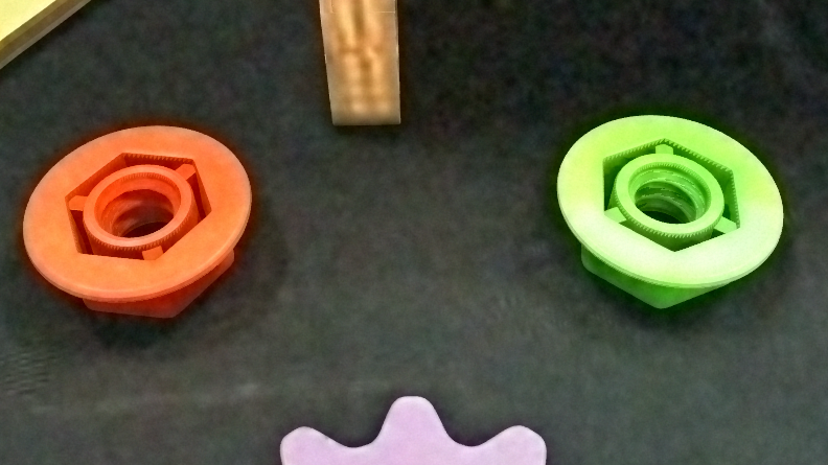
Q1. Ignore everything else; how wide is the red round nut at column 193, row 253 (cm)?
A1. ~3.4 cm

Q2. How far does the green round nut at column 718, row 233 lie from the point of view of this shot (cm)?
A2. ~14.7 cm

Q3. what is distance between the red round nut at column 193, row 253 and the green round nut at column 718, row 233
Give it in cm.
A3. ~7.8 cm

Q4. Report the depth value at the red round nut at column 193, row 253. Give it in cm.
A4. ~14.2 cm

